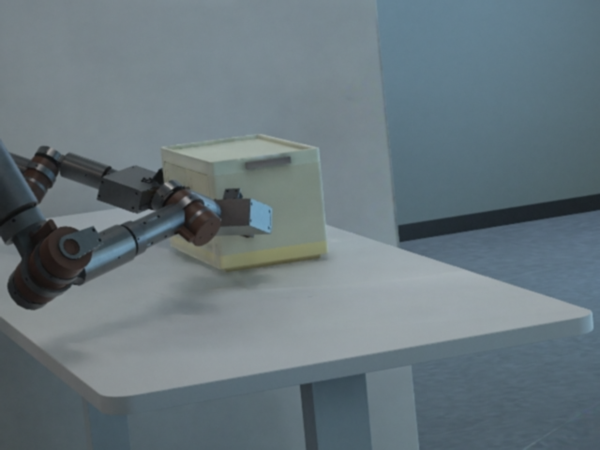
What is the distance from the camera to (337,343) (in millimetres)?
2682

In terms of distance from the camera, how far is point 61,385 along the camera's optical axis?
4207 mm

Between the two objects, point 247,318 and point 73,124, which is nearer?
point 247,318

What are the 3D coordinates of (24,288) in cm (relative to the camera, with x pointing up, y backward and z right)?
(-8.7, -274.4, -38.0)

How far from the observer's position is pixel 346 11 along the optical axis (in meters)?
4.352

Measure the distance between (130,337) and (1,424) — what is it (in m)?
1.394

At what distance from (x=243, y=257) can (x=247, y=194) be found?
0.104 meters

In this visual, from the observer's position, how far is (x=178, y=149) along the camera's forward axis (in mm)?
3542

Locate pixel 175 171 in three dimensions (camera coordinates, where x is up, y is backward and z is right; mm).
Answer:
(94, -3459, -216)

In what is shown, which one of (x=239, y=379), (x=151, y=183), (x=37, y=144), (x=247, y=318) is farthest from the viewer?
(x=37, y=144)

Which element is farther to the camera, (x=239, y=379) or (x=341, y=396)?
(x=341, y=396)

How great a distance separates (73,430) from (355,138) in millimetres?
888

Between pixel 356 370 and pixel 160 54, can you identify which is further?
pixel 160 54

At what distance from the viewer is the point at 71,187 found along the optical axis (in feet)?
13.671

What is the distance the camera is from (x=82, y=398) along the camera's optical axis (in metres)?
4.082

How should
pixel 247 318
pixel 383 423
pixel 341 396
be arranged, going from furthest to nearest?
pixel 383 423, pixel 247 318, pixel 341 396

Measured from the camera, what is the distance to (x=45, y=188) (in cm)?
362.7

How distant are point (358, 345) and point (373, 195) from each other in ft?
5.848

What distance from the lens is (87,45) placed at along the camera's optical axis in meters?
4.145

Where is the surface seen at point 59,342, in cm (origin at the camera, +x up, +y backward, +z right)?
(-16.9, -285.9, -34.6)

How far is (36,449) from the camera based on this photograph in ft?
13.785

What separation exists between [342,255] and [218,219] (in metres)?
0.432

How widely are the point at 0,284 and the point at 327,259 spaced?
0.560 m
